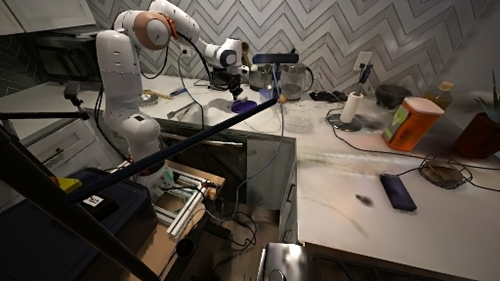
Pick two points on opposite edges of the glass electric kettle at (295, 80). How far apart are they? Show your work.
True span ≈ 20.8 cm
Endpoints: (281, 80), (313, 80)
Span in pixels = 313 - 281 = 32 px
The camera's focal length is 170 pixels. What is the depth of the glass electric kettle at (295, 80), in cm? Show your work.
Depth = focal length · true span / span in pixels = 170 · 20.8 / 32 = 110.5 cm
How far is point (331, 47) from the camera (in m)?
1.150
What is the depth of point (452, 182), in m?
0.658
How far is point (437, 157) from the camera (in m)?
0.808
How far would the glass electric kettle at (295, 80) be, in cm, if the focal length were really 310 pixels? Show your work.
Depth = focal length · true span / span in pixels = 310 · 20.8 / 32 = 201.5 cm
